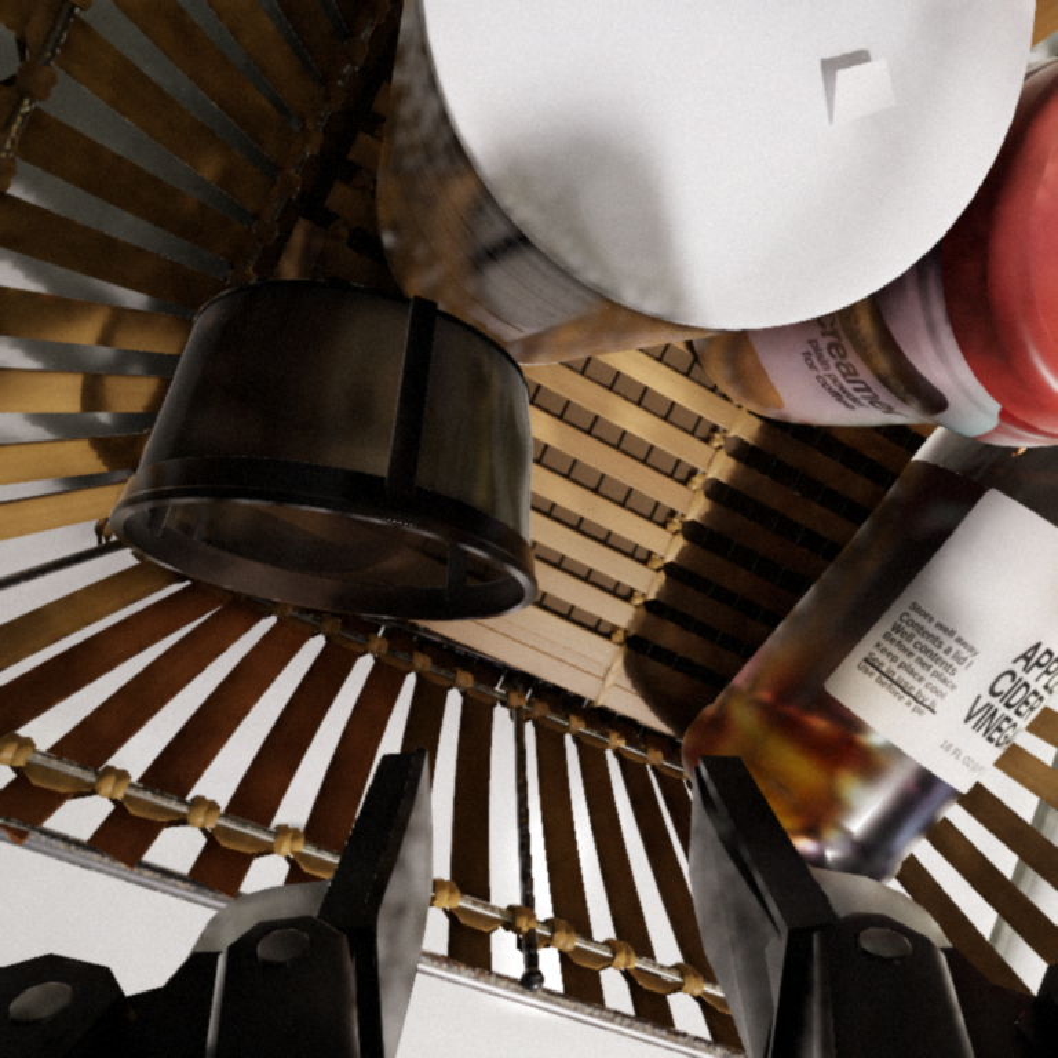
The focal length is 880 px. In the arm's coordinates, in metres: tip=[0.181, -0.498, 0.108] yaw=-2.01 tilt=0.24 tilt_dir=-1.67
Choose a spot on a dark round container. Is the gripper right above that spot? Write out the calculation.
Dark round container: pixel (367, 475)
Where the gripper would land: (439, 598)
Error right in the image ~ -0.024 m
Error up in the image ~ 0.045 m
Image right, in the arm's axes = (cos(yaw), sin(yaw)) = (cos(-2.01), sin(-2.01)) = (-0.425, -0.905)
Image up, in the arm's axes = (-sin(yaw), cos(yaw)) = (0.905, -0.425)
Move = error right * image right + error up * image up = -0.024 * (-0.425, -0.905) + 0.045 * (0.905, -0.425) = (0.051, 0.003) m
New position = tip + move = (0.181, -0.498) + (0.051, 0.003) = (0.232, -0.495) m
Length of the move = sqrt(0.051**2 + 0.003**2) = 0.051 m
Lined up (within 0.02 m)? 0.051 >= 0.02, so no
